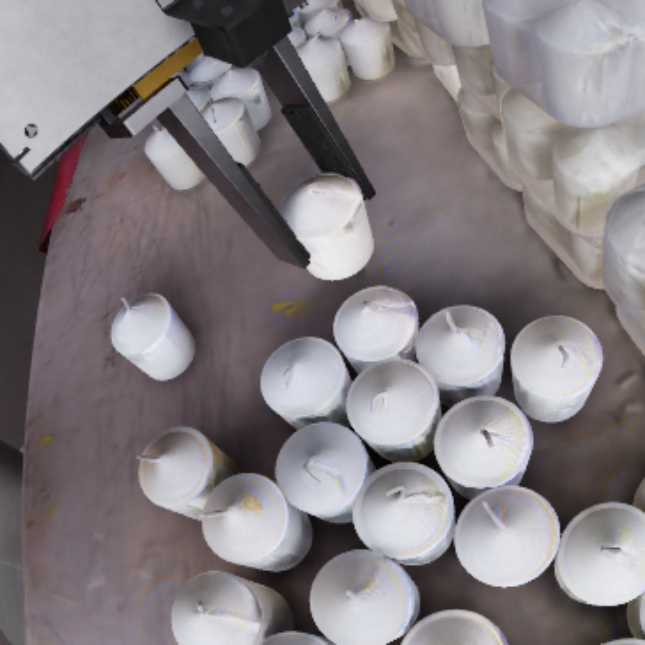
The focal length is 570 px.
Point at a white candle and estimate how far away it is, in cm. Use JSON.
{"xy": [484, 429], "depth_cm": 19.4}
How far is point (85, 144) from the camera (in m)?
0.478
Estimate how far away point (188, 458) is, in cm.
22.2
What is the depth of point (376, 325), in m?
0.238
